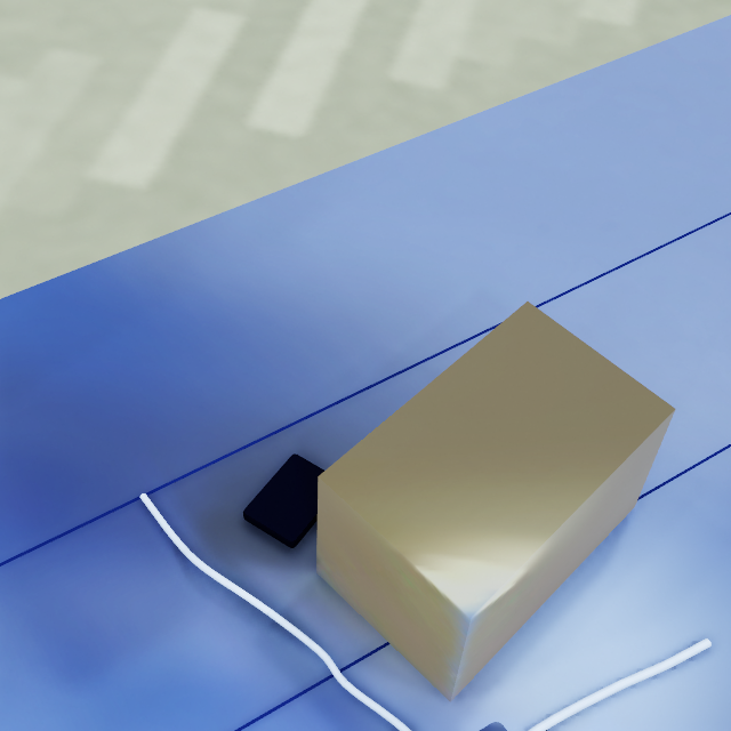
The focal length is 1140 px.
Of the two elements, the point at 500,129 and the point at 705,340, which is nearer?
the point at 705,340

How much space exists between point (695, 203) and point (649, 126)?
0.408 ft

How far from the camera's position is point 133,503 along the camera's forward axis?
0.894 meters

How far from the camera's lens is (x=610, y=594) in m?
0.861

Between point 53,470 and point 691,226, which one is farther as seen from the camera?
point 691,226

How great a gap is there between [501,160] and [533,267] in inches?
6.11

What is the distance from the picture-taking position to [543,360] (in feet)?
2.737

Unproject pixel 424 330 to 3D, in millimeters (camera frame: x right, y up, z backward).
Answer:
(53, 31, -1022)

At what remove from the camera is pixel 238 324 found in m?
1.017

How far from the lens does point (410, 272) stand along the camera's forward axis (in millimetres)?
1068

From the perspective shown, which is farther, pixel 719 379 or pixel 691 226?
pixel 691 226

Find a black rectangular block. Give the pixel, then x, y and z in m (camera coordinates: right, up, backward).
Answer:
(270,508), at (-0.074, -0.111, -0.881)

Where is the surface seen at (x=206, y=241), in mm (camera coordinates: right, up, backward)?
(-152, 118, -1082)

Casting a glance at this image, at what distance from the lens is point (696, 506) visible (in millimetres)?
914

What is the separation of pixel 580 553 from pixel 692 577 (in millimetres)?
96

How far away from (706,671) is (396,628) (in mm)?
229

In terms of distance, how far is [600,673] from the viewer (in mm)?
820

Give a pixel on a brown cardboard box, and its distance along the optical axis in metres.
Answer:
[460, 553], 0.728 metres

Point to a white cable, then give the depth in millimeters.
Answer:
(629, 682), 809 millimeters

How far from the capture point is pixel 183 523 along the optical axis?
884 mm
